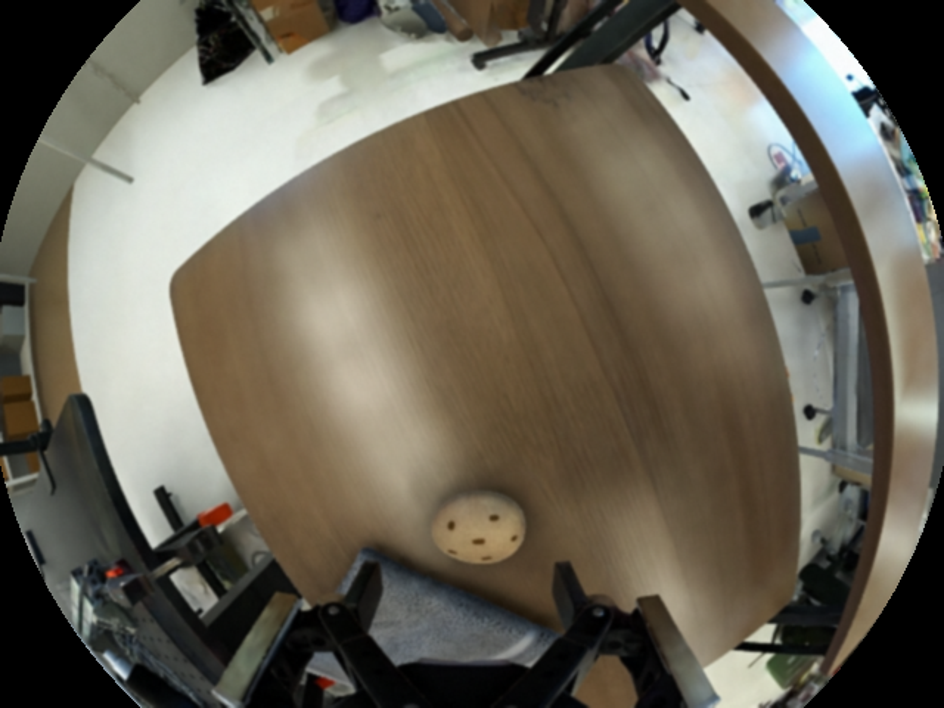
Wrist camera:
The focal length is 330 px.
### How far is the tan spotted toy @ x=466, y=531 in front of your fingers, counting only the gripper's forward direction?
Estimated 0.014 metres.

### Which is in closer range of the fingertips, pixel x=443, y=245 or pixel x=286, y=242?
pixel x=443, y=245

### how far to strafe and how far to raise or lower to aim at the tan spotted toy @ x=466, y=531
Roughly 0.000 metres left and 0.013 metres up.

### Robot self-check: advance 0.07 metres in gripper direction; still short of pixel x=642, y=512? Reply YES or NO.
NO

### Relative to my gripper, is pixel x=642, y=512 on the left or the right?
Hmm, right.

